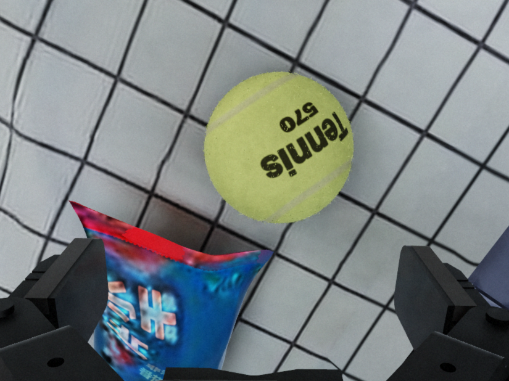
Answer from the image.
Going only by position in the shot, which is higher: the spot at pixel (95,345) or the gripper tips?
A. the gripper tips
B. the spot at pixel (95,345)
A
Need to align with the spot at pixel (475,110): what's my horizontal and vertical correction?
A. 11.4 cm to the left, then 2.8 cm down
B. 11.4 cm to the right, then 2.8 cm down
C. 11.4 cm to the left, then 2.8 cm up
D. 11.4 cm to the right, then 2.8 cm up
D
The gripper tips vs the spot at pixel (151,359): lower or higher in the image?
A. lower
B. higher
B
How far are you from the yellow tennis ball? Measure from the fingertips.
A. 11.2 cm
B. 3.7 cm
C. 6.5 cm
C
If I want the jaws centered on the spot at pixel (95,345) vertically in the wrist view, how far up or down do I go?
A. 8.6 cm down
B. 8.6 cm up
A
